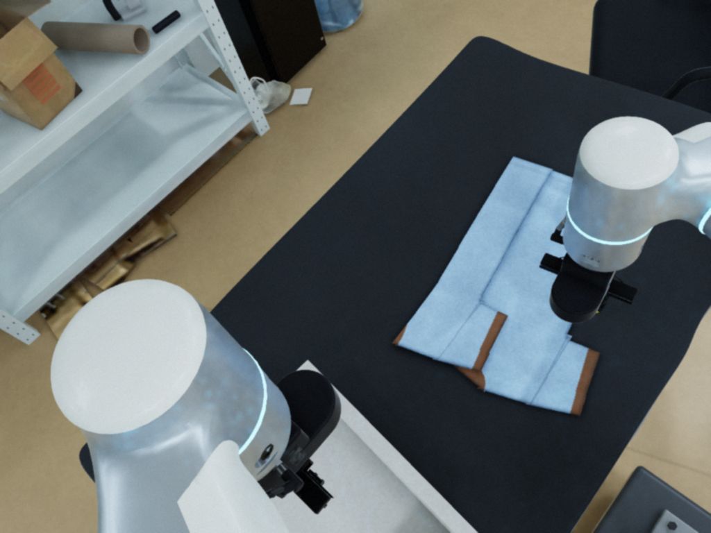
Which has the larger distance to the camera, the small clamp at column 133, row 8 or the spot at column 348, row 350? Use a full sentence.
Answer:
As for the small clamp at column 133, row 8 and the spot at column 348, row 350, the farther away is the small clamp at column 133, row 8.
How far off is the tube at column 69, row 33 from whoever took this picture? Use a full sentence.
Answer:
The distance from the camera to the tube at column 69, row 33 is 71.9 in.
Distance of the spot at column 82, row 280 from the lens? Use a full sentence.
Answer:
From the lens, the spot at column 82, row 280 is about 85.3 in away.
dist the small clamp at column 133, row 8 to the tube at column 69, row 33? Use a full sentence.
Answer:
Going straight from the small clamp at column 133, row 8 to the tube at column 69, row 33 covers 9.1 in.
